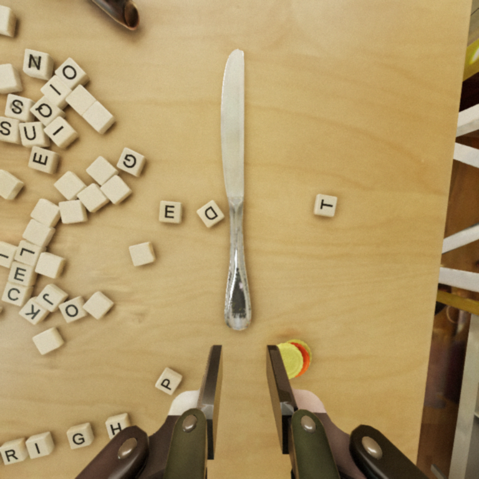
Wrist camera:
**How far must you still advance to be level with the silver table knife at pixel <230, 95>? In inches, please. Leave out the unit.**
2

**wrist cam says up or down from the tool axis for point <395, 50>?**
up

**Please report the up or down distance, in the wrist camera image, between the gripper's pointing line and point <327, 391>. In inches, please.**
down 3

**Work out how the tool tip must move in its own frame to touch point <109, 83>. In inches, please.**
left 5, up 8 and forward 2

